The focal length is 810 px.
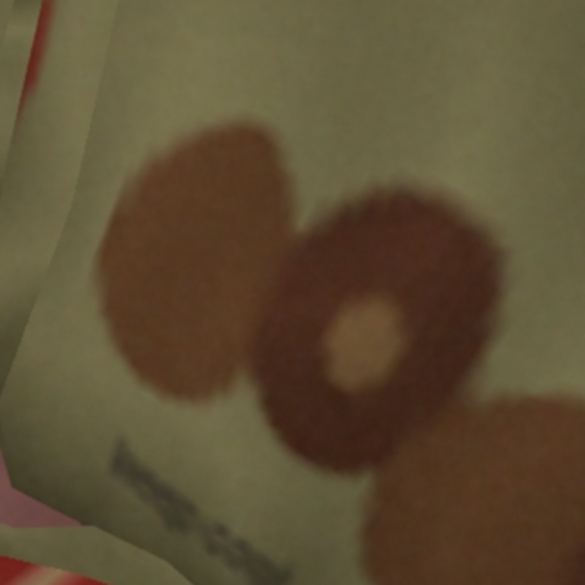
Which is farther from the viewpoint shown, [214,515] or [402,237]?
[214,515]

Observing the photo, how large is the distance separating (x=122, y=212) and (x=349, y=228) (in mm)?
24

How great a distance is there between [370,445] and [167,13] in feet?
0.146

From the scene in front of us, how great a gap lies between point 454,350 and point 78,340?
0.138 feet

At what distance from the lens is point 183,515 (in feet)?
0.311

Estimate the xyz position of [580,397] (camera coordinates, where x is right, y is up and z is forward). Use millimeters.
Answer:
(24, -9, 70)

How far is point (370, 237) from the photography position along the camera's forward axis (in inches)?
2.79

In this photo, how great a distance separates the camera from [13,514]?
0.119 m

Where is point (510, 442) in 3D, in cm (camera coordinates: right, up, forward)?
(1.9, -1.3, 7.4)

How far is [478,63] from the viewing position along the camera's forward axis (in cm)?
6.4

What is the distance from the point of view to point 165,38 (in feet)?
0.241

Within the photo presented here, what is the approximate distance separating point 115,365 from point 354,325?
0.098 feet

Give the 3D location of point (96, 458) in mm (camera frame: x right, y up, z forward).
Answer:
(-24, -21, 97)

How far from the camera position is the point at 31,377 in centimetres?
9.6

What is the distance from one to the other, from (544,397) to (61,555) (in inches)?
1.73

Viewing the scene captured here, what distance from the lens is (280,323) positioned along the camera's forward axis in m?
0.076

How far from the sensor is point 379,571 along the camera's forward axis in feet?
0.278

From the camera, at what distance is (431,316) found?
71 mm

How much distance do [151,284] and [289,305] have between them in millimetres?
15
